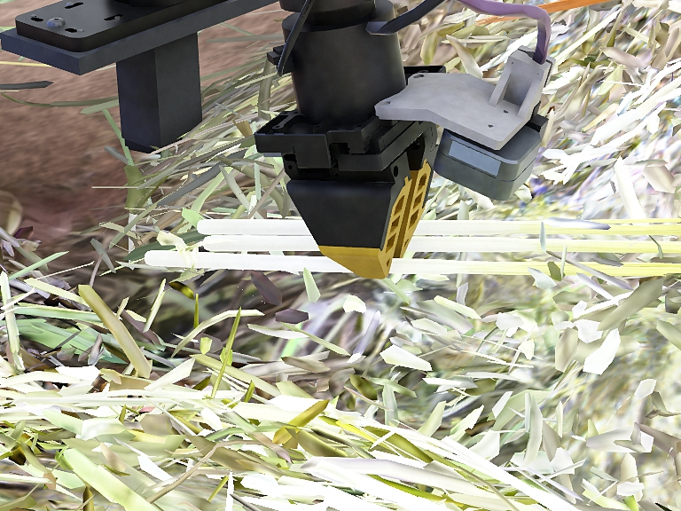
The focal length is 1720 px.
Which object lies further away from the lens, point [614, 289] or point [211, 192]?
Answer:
Point [211, 192].
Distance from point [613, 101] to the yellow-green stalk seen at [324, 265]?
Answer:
22.2 cm.
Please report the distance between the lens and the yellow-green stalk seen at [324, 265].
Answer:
92.9 cm.
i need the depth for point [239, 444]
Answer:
66.7 cm.
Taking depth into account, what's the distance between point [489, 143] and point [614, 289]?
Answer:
13.4 cm.
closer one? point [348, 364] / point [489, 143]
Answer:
Point [489, 143].
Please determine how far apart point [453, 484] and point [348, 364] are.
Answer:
34.6 cm.
